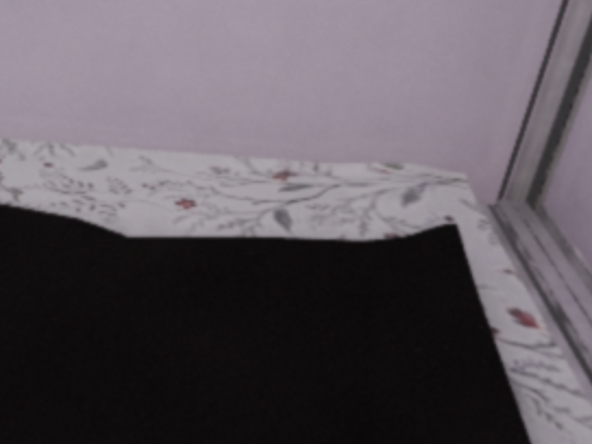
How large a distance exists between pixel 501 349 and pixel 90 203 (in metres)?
0.266

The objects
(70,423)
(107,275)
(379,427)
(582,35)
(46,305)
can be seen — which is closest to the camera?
(70,423)

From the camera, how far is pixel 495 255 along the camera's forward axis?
423 millimetres

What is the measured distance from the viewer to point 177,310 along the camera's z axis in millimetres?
332

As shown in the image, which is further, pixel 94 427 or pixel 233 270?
pixel 233 270

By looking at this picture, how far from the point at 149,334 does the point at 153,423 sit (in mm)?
55

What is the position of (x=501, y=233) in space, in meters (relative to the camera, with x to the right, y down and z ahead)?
(0.134, 0.007, 0.463)

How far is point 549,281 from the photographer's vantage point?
1.387ft

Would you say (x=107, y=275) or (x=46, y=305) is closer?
(x=46, y=305)

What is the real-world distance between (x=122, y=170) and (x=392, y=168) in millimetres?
208

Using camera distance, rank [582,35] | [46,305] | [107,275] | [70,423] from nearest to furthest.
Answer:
[70,423] → [46,305] → [107,275] → [582,35]

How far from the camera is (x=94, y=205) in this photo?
1.354 feet

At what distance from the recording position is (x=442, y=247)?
38.4 cm

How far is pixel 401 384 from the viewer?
0.311 meters

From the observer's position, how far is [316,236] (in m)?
0.417

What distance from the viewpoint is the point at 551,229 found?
0.489 meters

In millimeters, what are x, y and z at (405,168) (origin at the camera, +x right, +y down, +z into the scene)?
(78, -42, 495)

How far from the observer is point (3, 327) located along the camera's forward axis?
0.983 feet

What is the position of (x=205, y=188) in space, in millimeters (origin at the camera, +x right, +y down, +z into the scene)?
(-69, -25, 450)

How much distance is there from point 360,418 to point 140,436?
0.099 meters

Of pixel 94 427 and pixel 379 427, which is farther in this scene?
pixel 379 427

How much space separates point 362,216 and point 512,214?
0.117 m

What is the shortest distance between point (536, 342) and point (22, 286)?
0.912 feet
